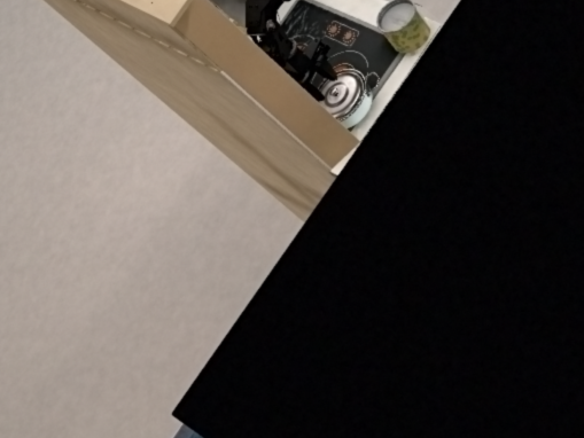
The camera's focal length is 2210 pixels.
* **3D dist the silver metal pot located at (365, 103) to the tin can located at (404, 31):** 0.4 feet
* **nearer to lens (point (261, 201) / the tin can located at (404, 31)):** The tin can located at (404, 31)
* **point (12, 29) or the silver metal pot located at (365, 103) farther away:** Point (12, 29)
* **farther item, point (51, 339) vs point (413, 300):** Point (51, 339)
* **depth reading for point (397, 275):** 9.5 feet
